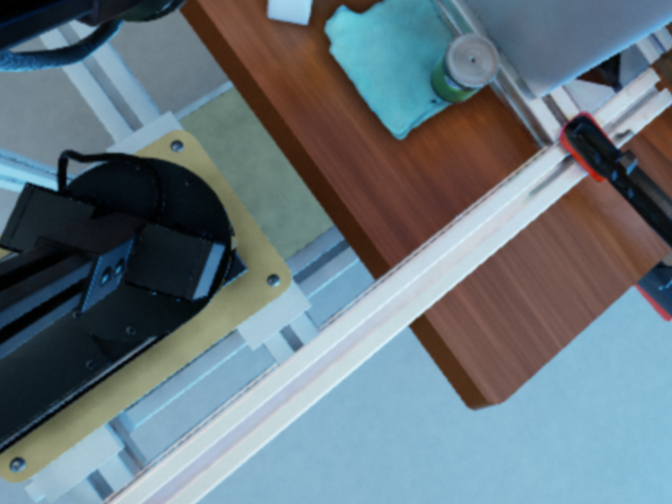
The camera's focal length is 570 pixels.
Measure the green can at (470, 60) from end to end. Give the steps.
Real size ≈ 6.7 cm
Edge pixels: (437, 94), (490, 41)
Size in the image = √((490 - 437)² + (94 - 41)²) = 75 px
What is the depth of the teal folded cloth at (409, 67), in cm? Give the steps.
Real size ≈ 11.0 cm
Edge pixels: (369, 9), (440, 111)
Size in the image = √((440 - 369)² + (111 - 9)²) = 124 px
Distance = focal length × real size / size in the image = 570 × 11.0 / 124 = 50.6 cm
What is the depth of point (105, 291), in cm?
24.4
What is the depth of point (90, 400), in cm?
37.6
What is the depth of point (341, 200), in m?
0.485
